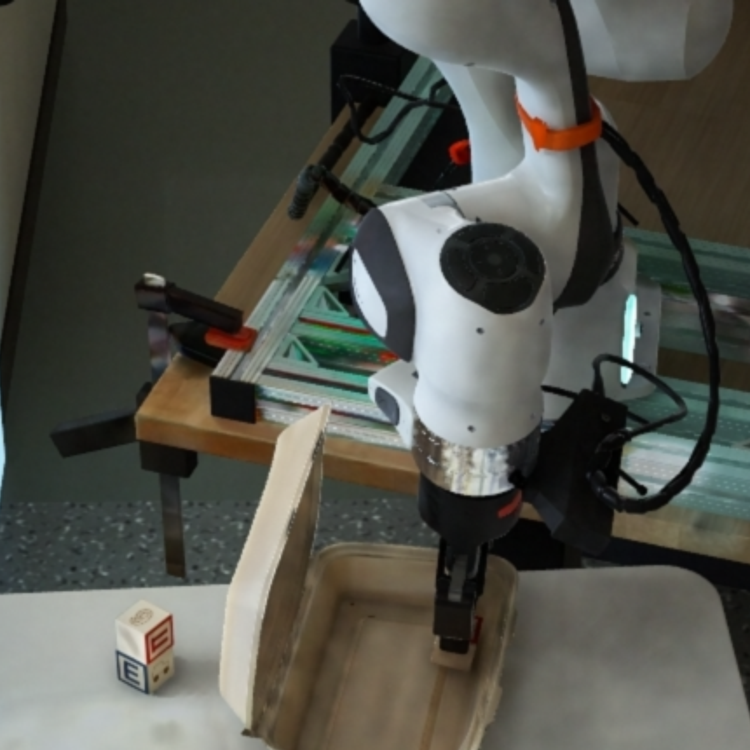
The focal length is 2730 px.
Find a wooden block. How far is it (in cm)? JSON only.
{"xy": [140, 634], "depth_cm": 196.1}
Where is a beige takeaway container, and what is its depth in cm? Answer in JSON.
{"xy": [358, 693], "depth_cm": 199.2}
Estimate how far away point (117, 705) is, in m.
1.989
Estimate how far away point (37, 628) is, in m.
2.053
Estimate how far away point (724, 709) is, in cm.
199.3
